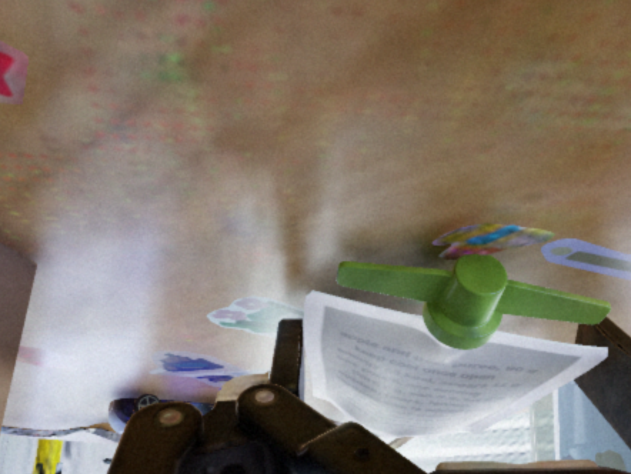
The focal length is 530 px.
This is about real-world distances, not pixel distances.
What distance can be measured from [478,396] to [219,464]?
0.302 ft

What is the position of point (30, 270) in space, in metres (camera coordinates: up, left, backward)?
(-0.008, 0.065, -0.124)

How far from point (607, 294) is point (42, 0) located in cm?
14.9

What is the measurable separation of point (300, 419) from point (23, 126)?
0.225 feet

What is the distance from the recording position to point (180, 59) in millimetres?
73

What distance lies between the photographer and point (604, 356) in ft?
0.43

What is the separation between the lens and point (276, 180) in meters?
0.10

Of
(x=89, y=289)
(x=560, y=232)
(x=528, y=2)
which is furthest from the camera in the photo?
(x=89, y=289)

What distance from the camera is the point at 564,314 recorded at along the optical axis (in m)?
0.12

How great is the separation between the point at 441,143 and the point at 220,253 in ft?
0.19

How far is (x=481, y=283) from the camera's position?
0.11 metres

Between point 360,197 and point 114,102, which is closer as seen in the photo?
point 114,102

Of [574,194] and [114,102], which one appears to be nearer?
[114,102]

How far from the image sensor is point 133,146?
8.9cm

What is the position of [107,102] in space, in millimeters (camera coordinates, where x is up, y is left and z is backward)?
(19, 30, -80)

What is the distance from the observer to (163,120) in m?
0.08

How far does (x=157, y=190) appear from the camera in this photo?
0.10m
